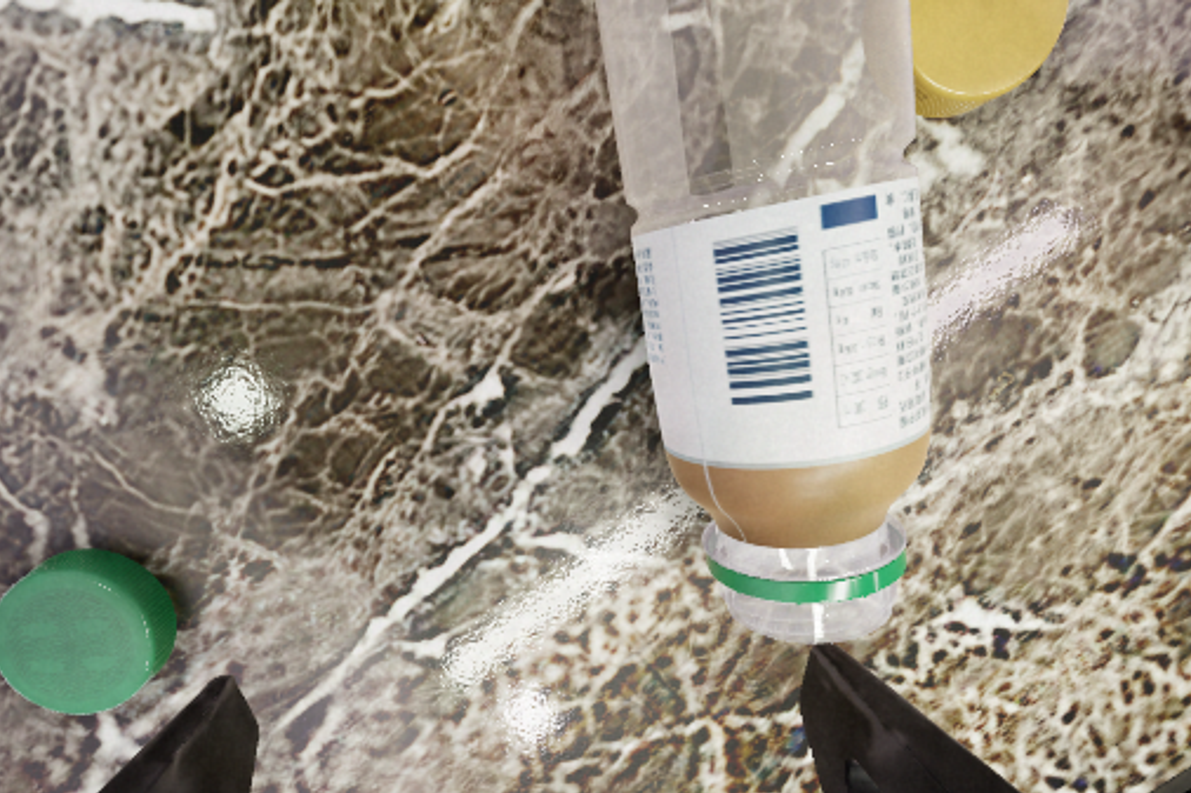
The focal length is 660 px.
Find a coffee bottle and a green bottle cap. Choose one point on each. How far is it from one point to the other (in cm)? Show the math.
Coffee bottle: pixel (754, 304), depth ≈ 11.4 cm
Green bottle cap: pixel (104, 617), depth ≈ 15.9 cm
Difference across the image ≈ 15.5 cm
Depth difference = 15.9 - 11.4 = 4.5 cm
Total distance = √(difference across the image² + depth difference²) = √(15.5² + 4.5²) = 16.1 cm
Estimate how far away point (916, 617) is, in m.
0.183
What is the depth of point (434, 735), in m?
0.183
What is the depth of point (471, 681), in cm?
18.0
